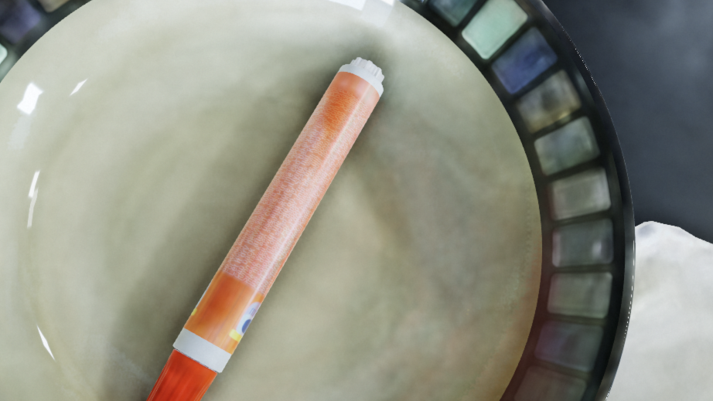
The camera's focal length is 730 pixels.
Question: What distance separates the orange marker at (224,320) from the camera?
Answer: 205 mm

Question: Tell me the distance between the point at (380,67) and the orange marker at (224,320).
Answer: 96 mm

Question: I want to know how far the point at (451,354) is from the camera.
Answer: 224 mm

Question: What depth does the camera see the point at (380,67) at?
Answer: 241 mm

Question: Depth to the point at (320,293), please.
Answer: 234 mm

Question: How do the point at (437,76) and the point at (628,13) compare, which is closer to the camera?
Answer: the point at (437,76)

